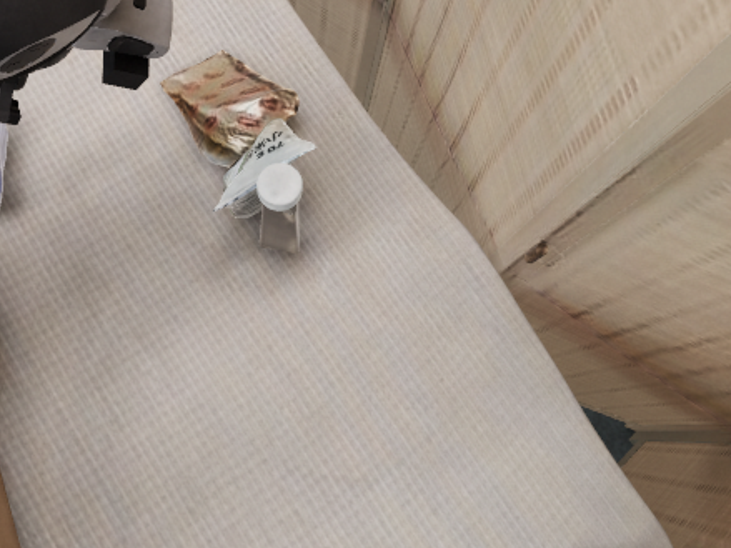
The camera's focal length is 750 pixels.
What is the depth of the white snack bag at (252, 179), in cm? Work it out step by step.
Real size: about 10.3 cm
Edge pixels: (228, 208), (293, 133)
Size in the image = sqrt((293 - 228)^2 + (208 - 133)^2) = 99 px
Distance = focal length * real size / size in the image = 750 * 10.3 / 99 = 78.0 cm
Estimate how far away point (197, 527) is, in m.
0.713
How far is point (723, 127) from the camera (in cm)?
45.8
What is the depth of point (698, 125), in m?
0.467
